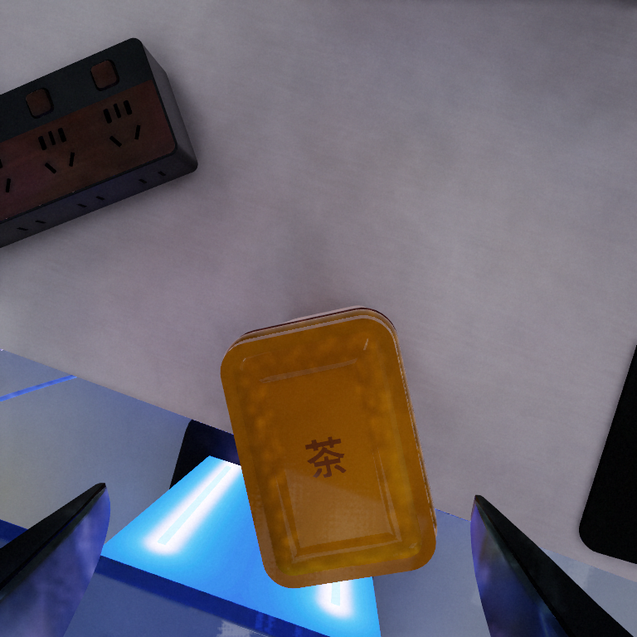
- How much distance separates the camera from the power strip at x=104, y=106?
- 9.1 in.
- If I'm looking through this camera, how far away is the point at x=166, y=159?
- 9.1 in.
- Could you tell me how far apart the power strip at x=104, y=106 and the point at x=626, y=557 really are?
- 15.9 in.
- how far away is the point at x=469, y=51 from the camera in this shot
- 9.6 in.
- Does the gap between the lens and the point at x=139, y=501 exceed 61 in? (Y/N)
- N.
